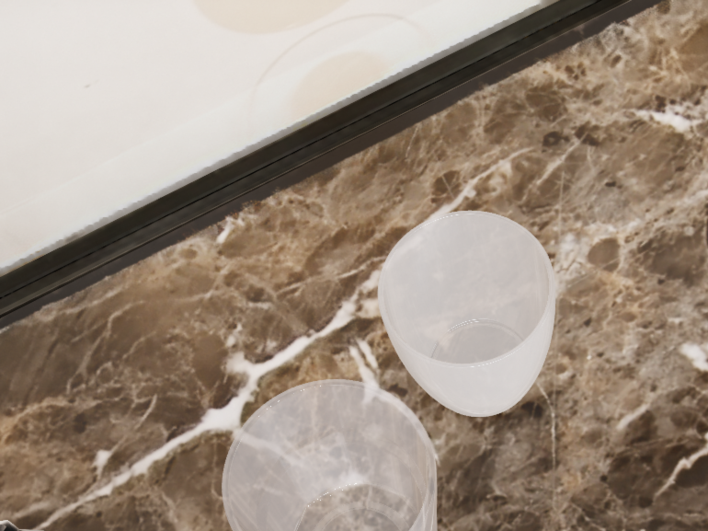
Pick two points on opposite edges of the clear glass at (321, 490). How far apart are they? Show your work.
Real size: about 8.7 cm
Opposite edges: (226, 459), (436, 529)
Apparent size = sqrt((436 - 226)^2 + (529 - 459)^2) = 221 px
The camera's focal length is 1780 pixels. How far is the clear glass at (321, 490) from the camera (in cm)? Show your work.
Depth = focal length * real size / apparent size = 1780 * 8.7 / 221 = 70.1 cm
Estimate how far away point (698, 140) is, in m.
0.847
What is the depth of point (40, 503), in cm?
79.5
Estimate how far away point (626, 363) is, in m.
0.801
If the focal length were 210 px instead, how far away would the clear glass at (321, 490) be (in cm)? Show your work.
Depth = focal length * real size / apparent size = 210 * 8.7 / 221 = 8.3 cm
